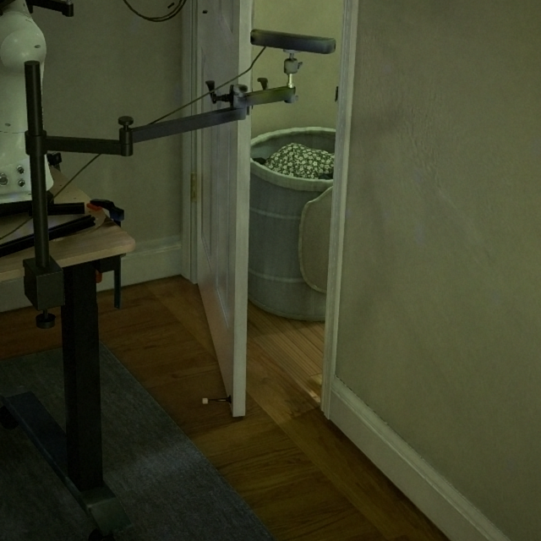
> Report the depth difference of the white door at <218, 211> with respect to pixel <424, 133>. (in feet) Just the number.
2.4
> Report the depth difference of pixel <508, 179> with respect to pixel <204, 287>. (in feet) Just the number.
-4.5
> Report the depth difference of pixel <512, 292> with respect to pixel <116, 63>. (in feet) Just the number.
-3.8
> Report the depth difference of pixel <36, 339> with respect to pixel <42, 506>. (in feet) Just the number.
2.4
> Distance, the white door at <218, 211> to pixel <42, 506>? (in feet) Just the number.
3.2
